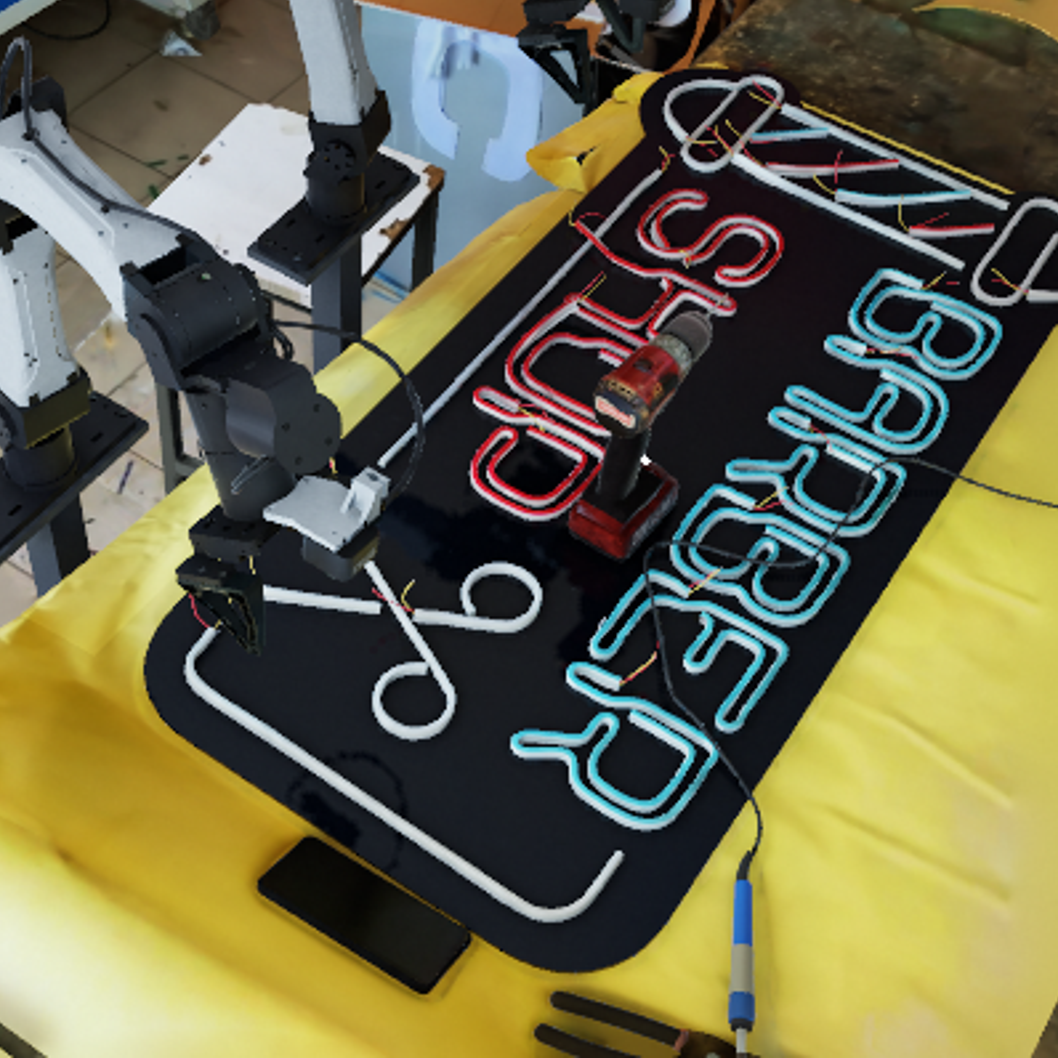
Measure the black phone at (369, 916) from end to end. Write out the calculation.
Physical span ~ 15.9 cm
Endpoints: (279, 861), (451, 966)
Apparent span = sqrt((451 - 279)**2 + (966 - 861)**2) = 202 px
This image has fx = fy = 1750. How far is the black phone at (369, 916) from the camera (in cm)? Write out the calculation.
Depth = focal length * physical span / apparent span = 1750 * 15.9 / 202 = 137.7 cm
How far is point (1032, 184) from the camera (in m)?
2.041
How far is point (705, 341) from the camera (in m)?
1.540
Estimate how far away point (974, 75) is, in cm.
217.7
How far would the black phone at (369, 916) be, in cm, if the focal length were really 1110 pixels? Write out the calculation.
Depth = focal length * physical span / apparent span = 1110 * 15.9 / 202 = 87.4 cm
